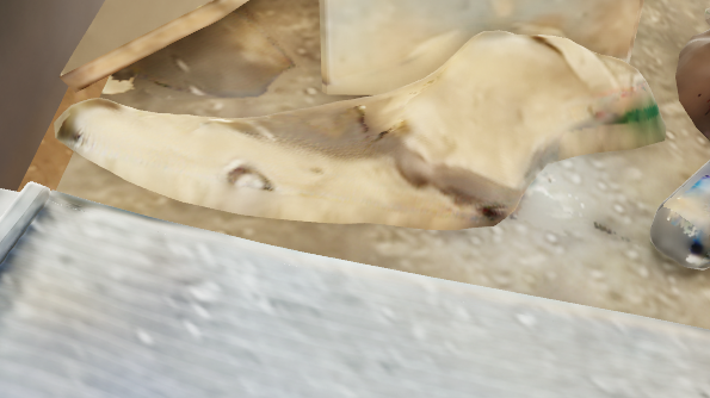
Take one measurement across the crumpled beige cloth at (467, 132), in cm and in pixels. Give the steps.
True size: about 32.9 cm
Endpoints: (143, 188), (655, 100)
Size in pixels = sqrt((655 - 143)^2 + (188 - 100)^2) = 520 px
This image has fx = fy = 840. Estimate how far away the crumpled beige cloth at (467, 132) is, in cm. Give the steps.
Distance from the camera = focal length * true size / size in pixels = 840 * 32.9 / 520 = 53.1 cm
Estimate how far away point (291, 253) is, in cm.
40.7
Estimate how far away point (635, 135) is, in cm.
53.6
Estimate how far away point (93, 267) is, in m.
0.409
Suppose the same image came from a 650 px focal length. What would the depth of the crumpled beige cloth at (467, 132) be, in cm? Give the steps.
Distance from the camera = focal length * true size / size in pixels = 650 * 32.9 / 520 = 41.1 cm
